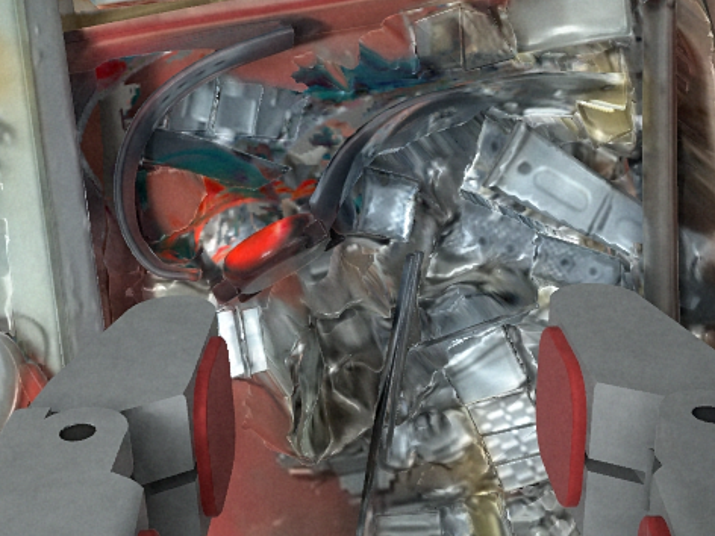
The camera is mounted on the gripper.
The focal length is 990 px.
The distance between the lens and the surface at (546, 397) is 20.0 centimetres.
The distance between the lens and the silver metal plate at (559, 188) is 29.4 centimetres.
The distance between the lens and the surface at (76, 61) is 33.2 centimetres.
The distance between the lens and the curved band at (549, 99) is 30.0 centimetres.
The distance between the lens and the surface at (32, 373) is 25.9 centimetres.
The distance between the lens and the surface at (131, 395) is 17.2 centimetres.
